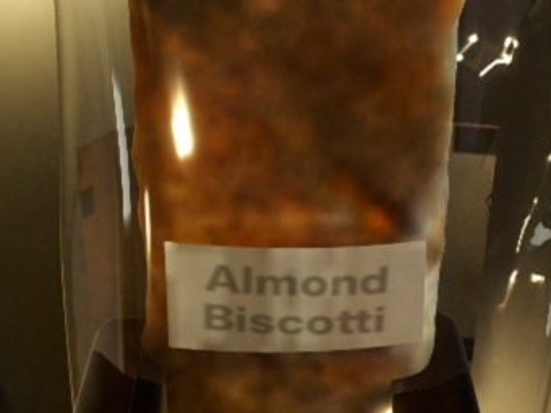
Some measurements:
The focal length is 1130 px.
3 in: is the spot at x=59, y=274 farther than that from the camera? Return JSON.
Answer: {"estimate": true}
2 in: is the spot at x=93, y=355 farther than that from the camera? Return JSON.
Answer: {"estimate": true}
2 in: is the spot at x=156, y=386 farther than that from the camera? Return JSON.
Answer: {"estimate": true}
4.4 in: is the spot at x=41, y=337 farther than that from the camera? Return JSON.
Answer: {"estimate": true}
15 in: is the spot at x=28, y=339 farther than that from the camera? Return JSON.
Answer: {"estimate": false}
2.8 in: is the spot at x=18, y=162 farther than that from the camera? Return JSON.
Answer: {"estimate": true}
